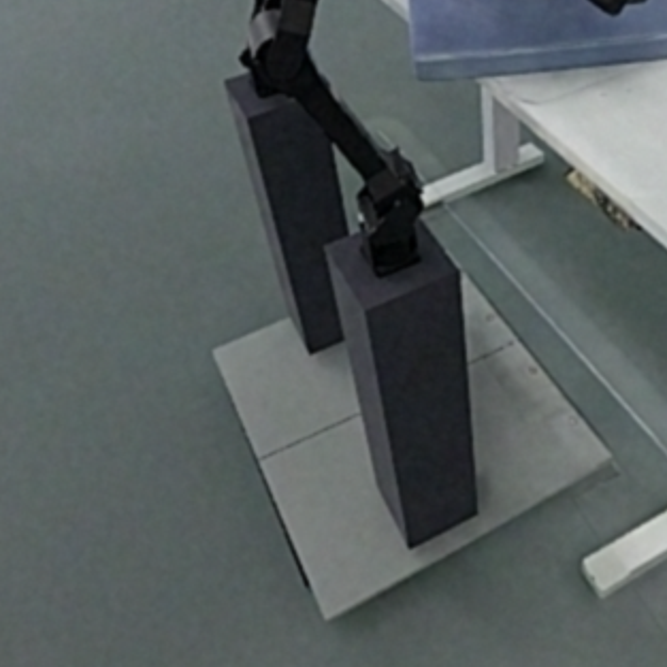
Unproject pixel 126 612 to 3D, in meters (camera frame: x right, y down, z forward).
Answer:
(-0.360, 0.483, 1.637)

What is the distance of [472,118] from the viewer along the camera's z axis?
243.3 centimetres

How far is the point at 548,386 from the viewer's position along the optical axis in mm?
1732

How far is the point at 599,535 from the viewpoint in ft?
5.137

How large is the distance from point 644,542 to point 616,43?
2.866ft

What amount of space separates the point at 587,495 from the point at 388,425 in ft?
1.811

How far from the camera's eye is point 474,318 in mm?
1879

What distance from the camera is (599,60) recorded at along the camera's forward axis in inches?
45.21

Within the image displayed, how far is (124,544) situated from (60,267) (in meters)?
0.852

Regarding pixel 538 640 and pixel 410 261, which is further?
pixel 538 640

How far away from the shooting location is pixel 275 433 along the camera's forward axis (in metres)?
1.771

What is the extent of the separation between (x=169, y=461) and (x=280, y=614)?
414 millimetres

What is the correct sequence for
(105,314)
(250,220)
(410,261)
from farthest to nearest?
(250,220) > (105,314) > (410,261)

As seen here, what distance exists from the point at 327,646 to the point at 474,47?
1025 millimetres

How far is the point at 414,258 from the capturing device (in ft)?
3.651

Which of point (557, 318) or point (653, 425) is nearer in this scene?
point (653, 425)

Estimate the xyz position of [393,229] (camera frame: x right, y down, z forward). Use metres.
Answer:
(0.075, -0.132, 1.043)

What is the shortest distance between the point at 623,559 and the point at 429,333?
0.629 m

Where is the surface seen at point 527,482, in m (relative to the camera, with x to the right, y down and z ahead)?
(0.365, 0.273, 1.607)

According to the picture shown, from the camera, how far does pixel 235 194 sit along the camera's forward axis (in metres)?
2.361

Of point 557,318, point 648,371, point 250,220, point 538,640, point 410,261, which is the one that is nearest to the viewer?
point 410,261

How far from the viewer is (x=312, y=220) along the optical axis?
1.617 metres
